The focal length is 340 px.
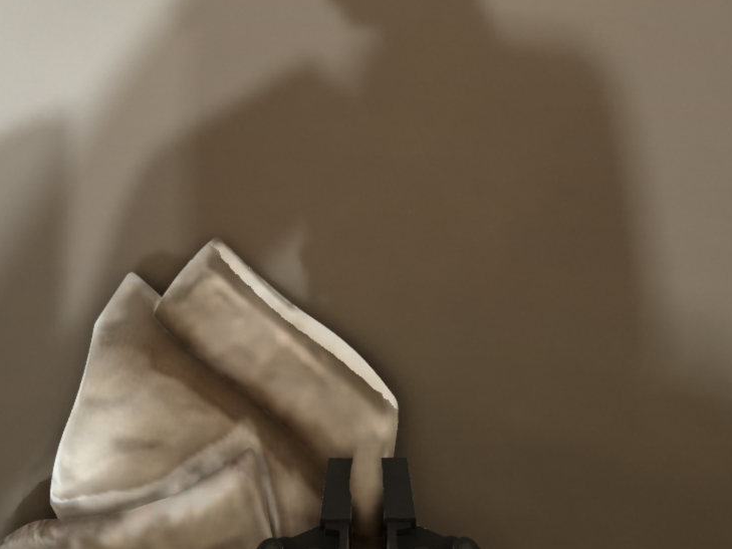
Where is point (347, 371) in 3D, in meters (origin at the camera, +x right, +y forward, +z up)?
(-0.008, 0.136, -0.040)

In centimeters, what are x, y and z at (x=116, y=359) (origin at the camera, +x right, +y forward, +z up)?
(-10.2, 13.8, -3.6)

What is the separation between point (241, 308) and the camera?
0.498ft

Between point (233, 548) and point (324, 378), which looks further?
point (324, 378)

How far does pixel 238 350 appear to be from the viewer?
13.7cm

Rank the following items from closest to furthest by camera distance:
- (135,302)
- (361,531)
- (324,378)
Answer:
(361,531)
(324,378)
(135,302)

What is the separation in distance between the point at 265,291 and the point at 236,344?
0.100ft

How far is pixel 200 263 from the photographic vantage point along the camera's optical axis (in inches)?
6.37

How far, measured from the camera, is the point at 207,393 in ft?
0.435

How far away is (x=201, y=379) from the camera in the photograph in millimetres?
135

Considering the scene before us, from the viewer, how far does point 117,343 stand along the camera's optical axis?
142 mm

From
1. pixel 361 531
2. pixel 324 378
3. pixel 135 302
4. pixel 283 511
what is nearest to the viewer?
pixel 361 531

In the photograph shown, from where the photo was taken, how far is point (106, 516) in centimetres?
11.4

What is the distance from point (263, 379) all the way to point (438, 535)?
0.078 meters

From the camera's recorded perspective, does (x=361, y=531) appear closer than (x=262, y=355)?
Yes

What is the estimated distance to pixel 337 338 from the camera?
14.8 centimetres

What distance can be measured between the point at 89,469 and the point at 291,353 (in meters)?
0.080

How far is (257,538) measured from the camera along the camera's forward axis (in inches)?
3.86

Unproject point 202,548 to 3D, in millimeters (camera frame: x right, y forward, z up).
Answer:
(-50, 100, -83)

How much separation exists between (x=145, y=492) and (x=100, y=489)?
0.052 feet

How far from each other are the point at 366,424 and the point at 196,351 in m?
0.074

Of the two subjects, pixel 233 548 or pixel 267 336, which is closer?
pixel 233 548
